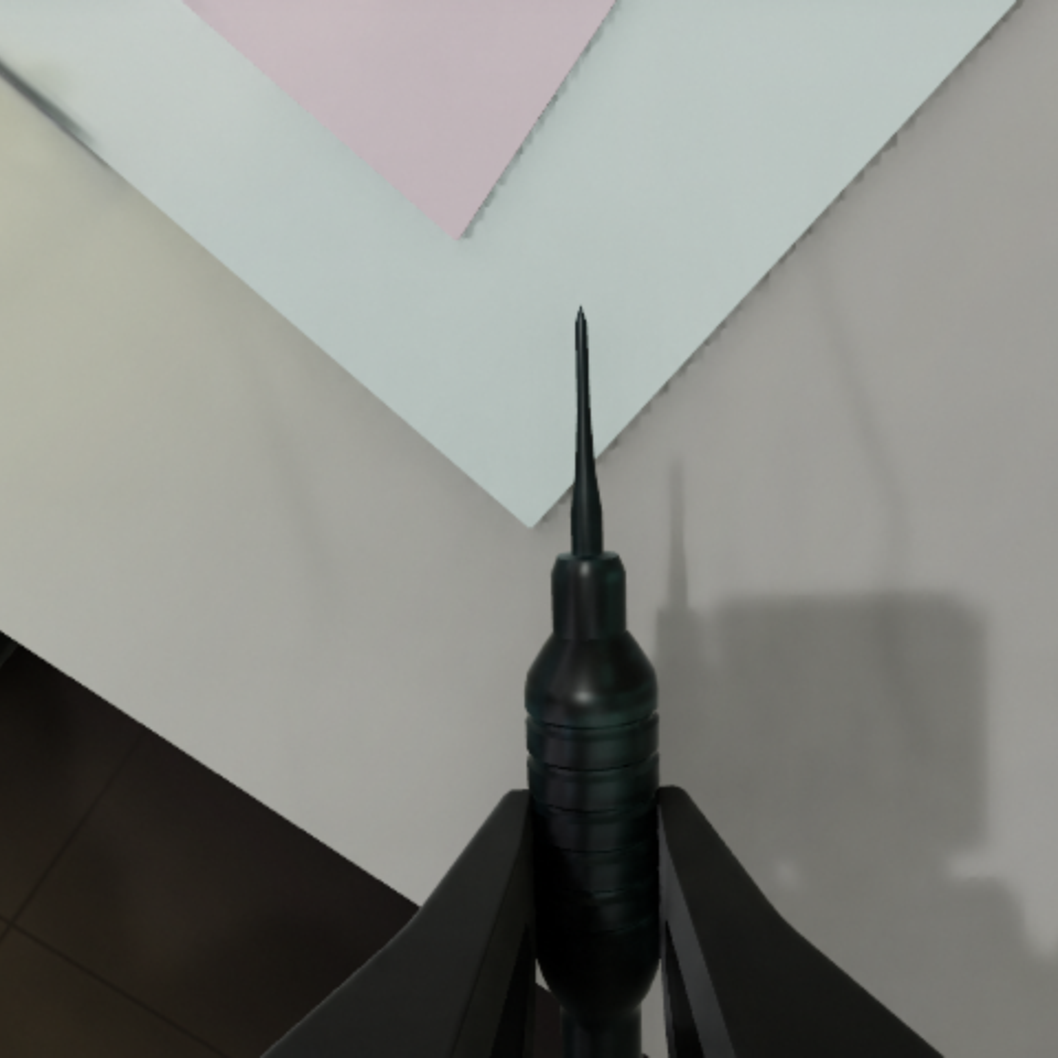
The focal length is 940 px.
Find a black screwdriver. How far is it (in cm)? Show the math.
Position in the image: (571, 699)
Edge pixels: (524, 683), (656, 679)
Span in the image = sqrt((656 - 524)**2 + (683 - 679)**2) = 132 px
Actual span ~ 1.5 cm
Distance from the camera = focal length * actual span / span in the image = 940 * 1.5 / 132 = 10.7 cm
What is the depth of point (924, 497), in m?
0.168
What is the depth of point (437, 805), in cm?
17.8
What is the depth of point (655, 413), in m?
0.165
